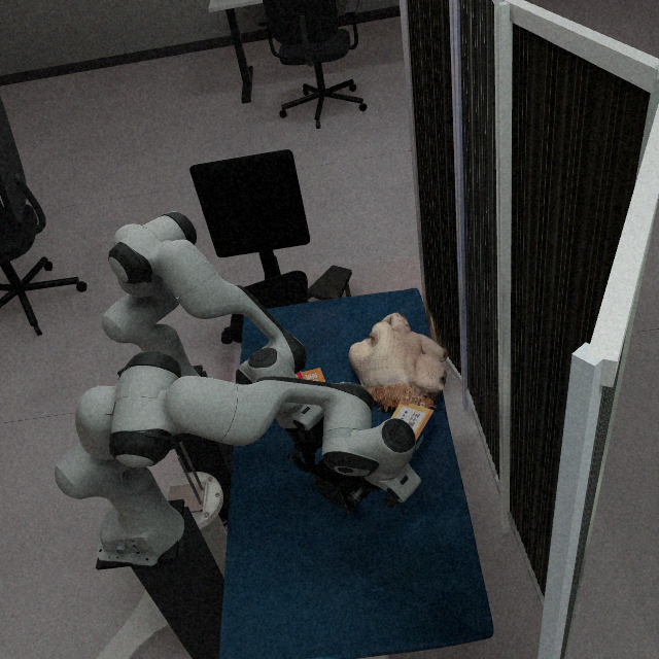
Of the spot at pixel (252, 184) and the beige fringed cloth at (412, 361), nearest the camera position is the beige fringed cloth at (412, 361).
The depth of the spot at pixel (130, 563) is 1.72 meters.
Of the spot at pixel (649, 74) and the spot at pixel (385, 318), nearest the camera position is the spot at pixel (649, 74).
